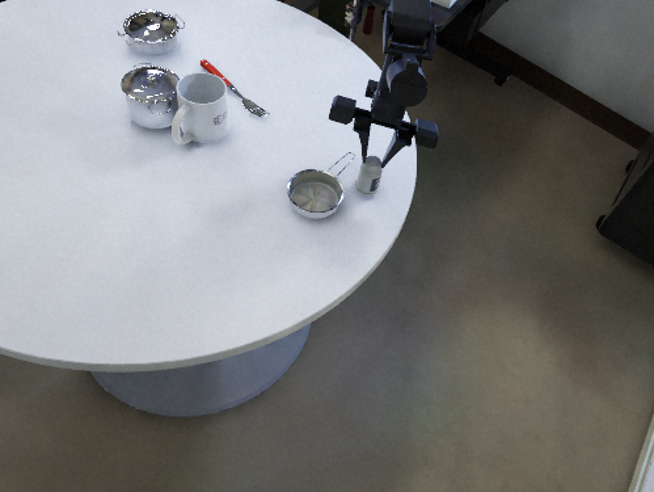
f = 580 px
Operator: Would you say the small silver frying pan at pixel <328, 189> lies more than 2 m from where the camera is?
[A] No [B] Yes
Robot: [A]
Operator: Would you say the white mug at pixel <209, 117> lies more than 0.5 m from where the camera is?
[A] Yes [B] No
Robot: [A]
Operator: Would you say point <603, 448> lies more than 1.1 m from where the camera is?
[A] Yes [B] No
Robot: [A]
